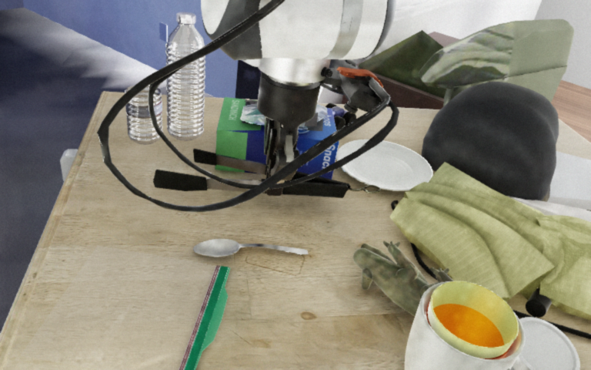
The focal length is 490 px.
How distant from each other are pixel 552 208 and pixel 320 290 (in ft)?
1.383

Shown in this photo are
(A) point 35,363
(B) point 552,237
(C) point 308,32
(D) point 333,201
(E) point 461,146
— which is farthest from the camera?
(E) point 461,146

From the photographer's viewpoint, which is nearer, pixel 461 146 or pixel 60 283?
pixel 60 283

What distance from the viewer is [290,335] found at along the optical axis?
537mm

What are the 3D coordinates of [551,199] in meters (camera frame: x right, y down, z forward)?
(0.431, 0.024, 0.824)

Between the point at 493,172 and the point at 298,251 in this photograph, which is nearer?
the point at 298,251

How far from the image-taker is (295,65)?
1.809ft

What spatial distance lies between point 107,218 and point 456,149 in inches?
22.48

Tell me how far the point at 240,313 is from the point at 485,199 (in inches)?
15.63

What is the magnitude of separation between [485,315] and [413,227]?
0.224 metres

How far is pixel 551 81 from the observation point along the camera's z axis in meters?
1.188

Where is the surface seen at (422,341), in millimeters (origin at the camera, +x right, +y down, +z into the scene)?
(113, 139, 436)

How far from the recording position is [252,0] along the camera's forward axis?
38.7 centimetres

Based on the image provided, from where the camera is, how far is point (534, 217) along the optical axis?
2.311ft

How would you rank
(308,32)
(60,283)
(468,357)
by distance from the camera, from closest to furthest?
(468,357) < (308,32) < (60,283)

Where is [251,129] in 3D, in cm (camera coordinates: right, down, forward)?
(-7.0, -8.6, 77.0)

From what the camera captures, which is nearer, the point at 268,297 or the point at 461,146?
the point at 268,297

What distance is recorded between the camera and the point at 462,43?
3.529 feet

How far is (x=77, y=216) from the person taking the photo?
0.657 m

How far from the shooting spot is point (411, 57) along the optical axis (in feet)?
5.246

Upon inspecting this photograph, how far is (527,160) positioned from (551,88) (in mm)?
547

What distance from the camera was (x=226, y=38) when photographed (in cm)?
36.6

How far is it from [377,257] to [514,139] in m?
0.353
